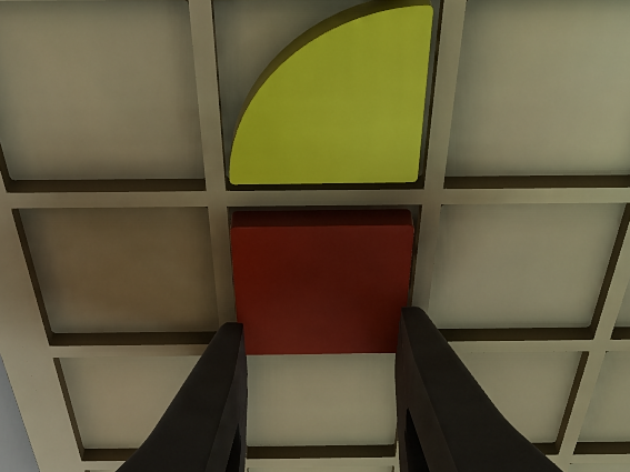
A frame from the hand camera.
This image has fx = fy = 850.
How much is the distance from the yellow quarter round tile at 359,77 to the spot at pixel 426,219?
The distance from the yellow quarter round tile at 359,77 to the spot at pixel 426,219 is 2.5 centimeters.
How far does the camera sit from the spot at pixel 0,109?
From the viewpoint of this photo, the spot at pixel 0,109 is 10.8 centimeters away.
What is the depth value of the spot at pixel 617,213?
The distance from the camera to the spot at pixel 617,213 is 12.1 centimeters.
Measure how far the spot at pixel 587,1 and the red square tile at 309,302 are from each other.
The distance from the spot at pixel 587,1 to the red square tile at 309,302 is 5.5 centimeters.
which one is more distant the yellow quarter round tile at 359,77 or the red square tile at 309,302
Measured from the camera, the farther of the yellow quarter round tile at 359,77 and the red square tile at 309,302 is the red square tile.
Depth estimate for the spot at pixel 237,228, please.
The camera sees the spot at pixel 237,228 at a depth of 11.4 centimeters.
